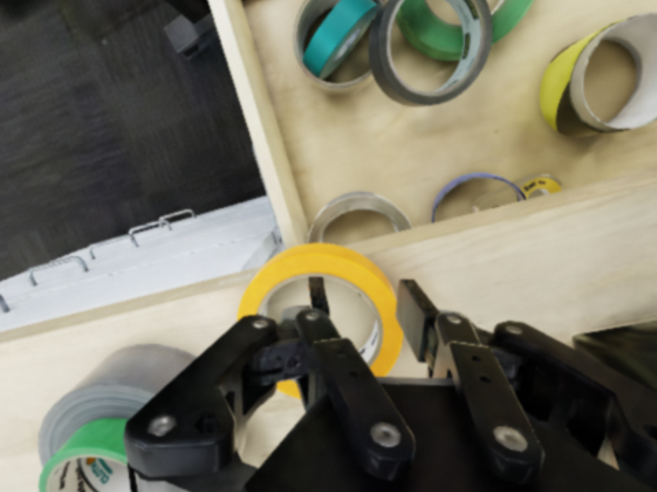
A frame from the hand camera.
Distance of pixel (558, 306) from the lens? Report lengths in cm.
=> About 23.8 cm.
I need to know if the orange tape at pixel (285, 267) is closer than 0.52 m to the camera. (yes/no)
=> Yes.
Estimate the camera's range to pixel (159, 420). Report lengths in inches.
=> It's roughly 2.9 in from the lens.
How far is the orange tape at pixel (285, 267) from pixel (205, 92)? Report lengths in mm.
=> 1009 mm or so.
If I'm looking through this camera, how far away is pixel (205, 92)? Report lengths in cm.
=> Pixel (205, 92) sits about 102.5 cm away.
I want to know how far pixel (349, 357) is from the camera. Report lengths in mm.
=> The camera is 94 mm from pixel (349, 357).
